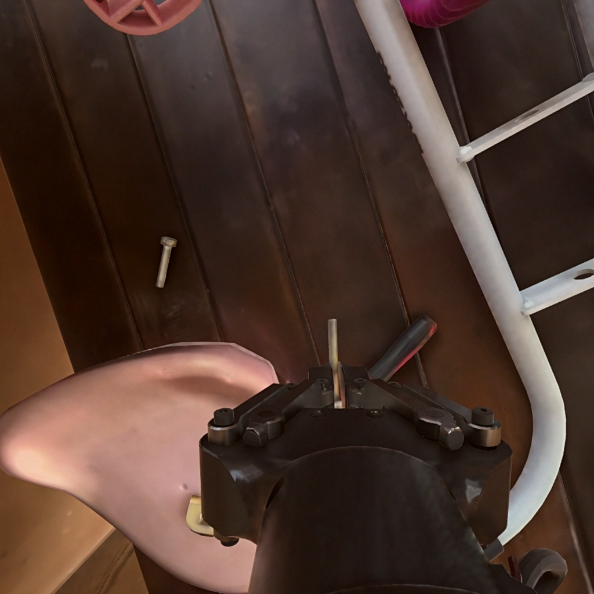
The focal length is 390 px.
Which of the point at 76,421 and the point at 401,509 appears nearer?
the point at 401,509

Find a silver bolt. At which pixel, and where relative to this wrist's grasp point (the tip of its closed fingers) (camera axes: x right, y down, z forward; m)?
(172, 243), offset (-0.126, -0.085, 0.095)

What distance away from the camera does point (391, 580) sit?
55mm

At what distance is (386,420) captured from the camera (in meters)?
0.13

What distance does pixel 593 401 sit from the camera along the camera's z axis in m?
0.29

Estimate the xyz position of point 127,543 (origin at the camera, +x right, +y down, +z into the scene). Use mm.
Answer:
(-396, 575, 920)

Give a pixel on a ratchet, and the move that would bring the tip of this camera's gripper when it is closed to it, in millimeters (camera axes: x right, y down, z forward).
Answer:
[400,350], offset (56, 0, 62)

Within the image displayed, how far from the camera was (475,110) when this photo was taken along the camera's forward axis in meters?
0.29

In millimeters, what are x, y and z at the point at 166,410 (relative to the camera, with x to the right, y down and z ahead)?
(-96, 83, 289)

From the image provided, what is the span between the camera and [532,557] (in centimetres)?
9.5

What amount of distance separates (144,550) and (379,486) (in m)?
0.36

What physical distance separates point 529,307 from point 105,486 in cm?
35.0

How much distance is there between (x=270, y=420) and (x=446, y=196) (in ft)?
0.58

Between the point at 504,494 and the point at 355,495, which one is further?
the point at 504,494

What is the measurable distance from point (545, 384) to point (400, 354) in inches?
3.80

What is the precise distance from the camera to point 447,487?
3.68 inches

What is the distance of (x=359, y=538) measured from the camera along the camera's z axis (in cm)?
6.3

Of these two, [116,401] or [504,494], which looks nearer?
[504,494]

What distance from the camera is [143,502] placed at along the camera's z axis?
1.071 ft
